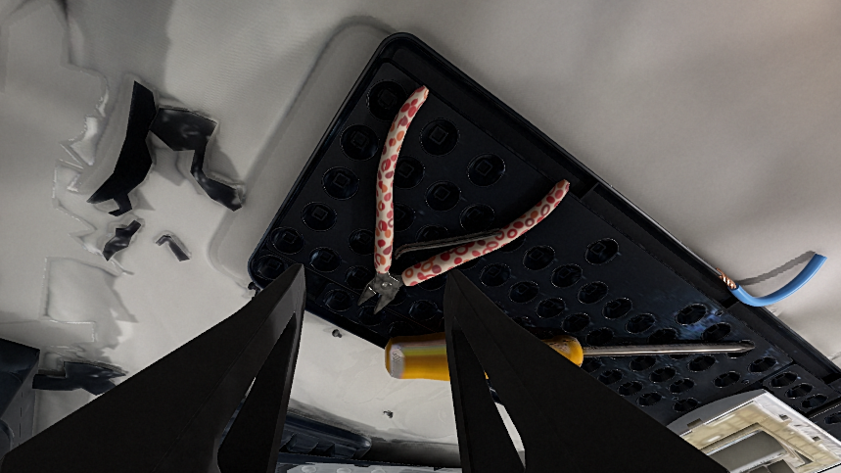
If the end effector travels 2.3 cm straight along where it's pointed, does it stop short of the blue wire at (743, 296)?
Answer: yep
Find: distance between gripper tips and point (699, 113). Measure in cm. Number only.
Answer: 14.4
